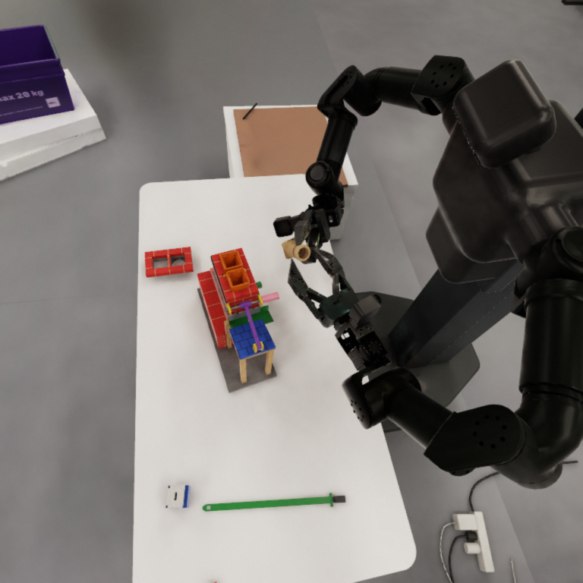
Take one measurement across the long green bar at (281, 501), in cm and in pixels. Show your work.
Physical size ~ 31.2 cm
Edges: (205, 504), (345, 499)
Size in the image = sqrt((345 - 205)**2 + (504 - 499)**2) = 140 px
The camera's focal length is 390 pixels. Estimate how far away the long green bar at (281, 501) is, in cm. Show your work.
Distance from the camera = focal length * physical size / size in the image = 390 * 31.2 / 140 = 86.9 cm
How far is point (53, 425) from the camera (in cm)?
163.6
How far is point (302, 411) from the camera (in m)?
0.98
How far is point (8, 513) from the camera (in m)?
1.47
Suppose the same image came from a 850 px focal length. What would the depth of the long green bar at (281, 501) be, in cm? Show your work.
Distance from the camera = focal length * physical size / size in the image = 850 * 31.2 / 140 = 189.4 cm
